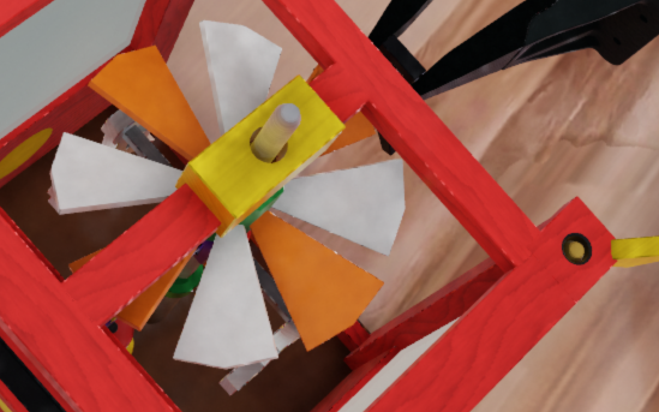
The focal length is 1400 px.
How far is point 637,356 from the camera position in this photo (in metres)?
0.52

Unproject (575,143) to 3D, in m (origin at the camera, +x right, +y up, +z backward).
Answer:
(0.095, 0.024, -0.534)

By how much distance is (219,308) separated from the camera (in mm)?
331

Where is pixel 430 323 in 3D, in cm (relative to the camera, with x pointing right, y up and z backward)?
(2.9, -3.4, -40.2)

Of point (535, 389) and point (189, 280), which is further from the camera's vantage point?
point (535, 389)

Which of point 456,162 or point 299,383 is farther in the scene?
point 299,383

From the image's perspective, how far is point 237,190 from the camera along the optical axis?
303 mm

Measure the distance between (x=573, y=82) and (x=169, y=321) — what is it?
0.614 ft

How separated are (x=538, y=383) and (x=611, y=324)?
1.51 inches

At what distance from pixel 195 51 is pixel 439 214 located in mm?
106

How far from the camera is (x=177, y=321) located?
1.524ft

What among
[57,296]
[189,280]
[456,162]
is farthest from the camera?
[189,280]

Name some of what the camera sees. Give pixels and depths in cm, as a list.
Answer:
- fan [235, 324]: 32.9 cm

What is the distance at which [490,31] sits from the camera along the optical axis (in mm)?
390

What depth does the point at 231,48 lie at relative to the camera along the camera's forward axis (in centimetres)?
34.8

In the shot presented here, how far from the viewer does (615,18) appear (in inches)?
16.07

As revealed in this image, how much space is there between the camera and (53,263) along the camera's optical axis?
45.9cm

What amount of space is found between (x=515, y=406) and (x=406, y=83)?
0.657 ft
